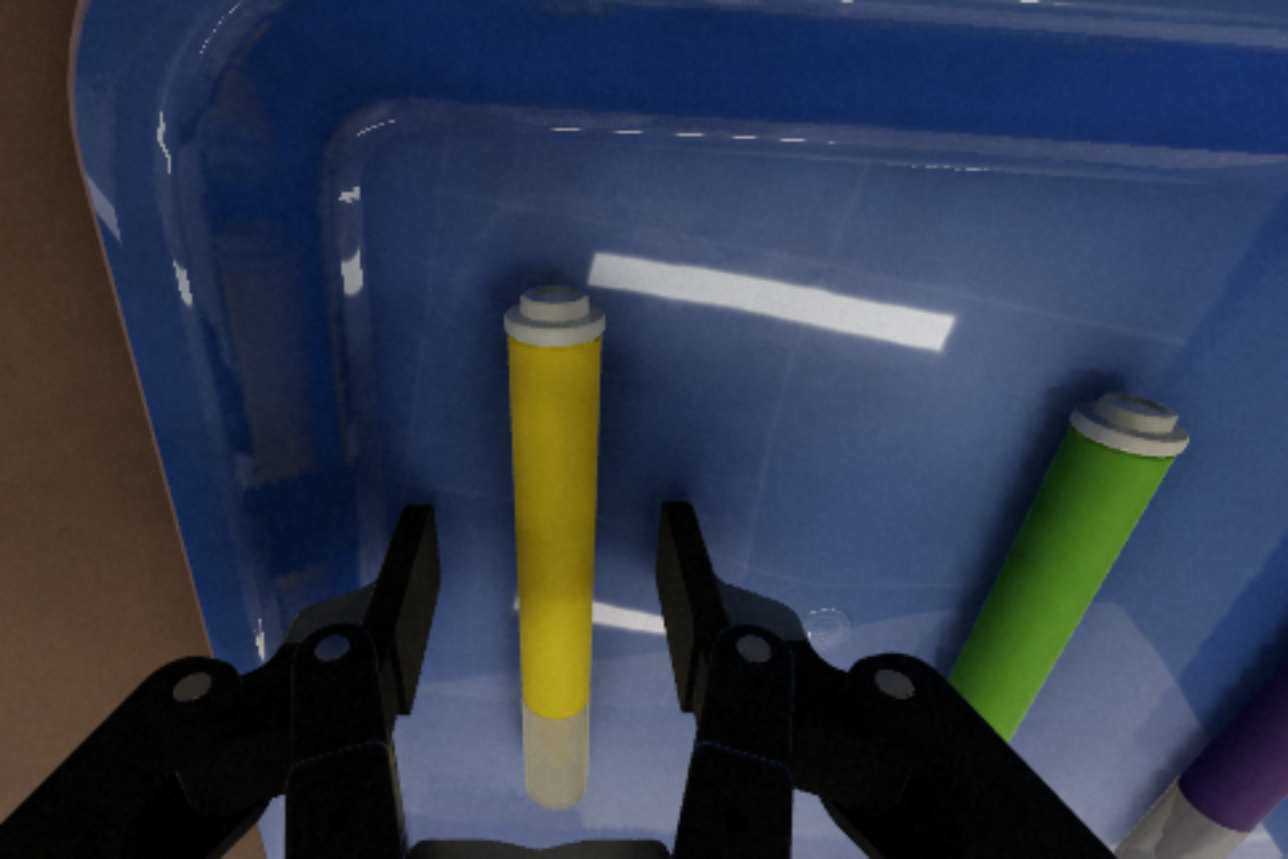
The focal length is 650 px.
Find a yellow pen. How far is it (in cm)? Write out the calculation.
Pixel: (566, 574)
Edges: (514, 502), (597, 502)
Apparent size = 597 - 514 = 83 px
Actual size ≈ 1.6 cm
Distance from the camera = focal length × actual size / apparent size = 650 × 1.6 / 83 = 12.5 cm
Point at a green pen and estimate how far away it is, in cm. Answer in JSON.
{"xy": [1134, 444], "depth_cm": 11.3}
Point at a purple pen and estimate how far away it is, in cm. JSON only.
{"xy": [1254, 756], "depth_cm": 15.9}
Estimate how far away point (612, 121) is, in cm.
10.3
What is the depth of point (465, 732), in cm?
17.3
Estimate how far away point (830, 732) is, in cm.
9.2
